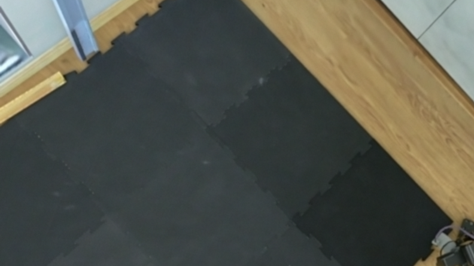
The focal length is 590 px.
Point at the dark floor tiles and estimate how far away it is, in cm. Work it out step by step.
Pixel: (93, 109)
Edges: (67, 73), (153, 172)
Span in the image = sqrt((153 - 67)**2 + (172 - 73)**2) = 131 px
Actual span ~ 49.8 cm
Distance = focal length * actual span / span in the image = 590 * 49.8 / 131 = 224.3 cm
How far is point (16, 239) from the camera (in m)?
2.056
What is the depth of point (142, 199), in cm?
216.9
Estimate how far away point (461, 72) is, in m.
2.431
